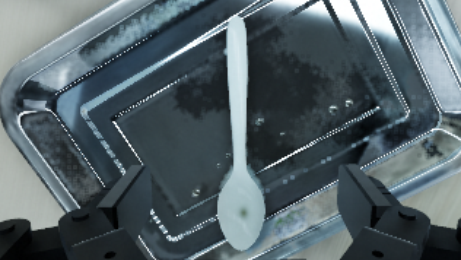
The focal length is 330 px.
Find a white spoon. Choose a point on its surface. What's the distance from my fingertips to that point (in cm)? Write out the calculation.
Where the fingertips would meet: at (244, 181), depth ≈ 14.9 cm
White spoon: at (250, 211), depth ≈ 22.4 cm
Forward = object depth - fingertip depth = 22.4 - 14.9 = 7.5 cm
Right of the fingertips ≈ 0.4 cm
Down from the fingertips ≈ 3.9 cm
Straight-line distance = √(forward² + right² + down²) = √(7.5² + 0.4² + 3.9²) = 8.5 cm
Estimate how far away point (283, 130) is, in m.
0.216
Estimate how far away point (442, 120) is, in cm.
21.2
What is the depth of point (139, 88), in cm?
21.0
